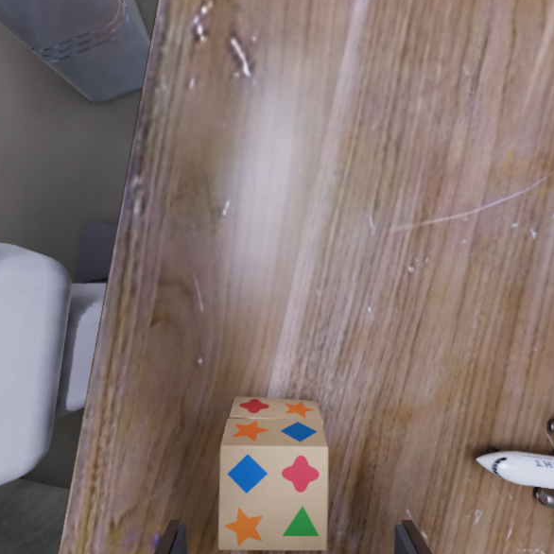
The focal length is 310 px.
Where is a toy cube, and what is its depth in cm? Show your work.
Pixel: (287, 456)
Endpoints: (219, 473), (328, 473)
Size in the image = 328 - 219 = 109 px
Real size ≈ 4.9 cm
Depth = focal length · real size / size in the image = 310 · 4.9 / 109 = 13.9 cm
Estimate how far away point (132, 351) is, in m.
0.184
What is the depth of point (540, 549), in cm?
19.3
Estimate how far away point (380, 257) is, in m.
0.180
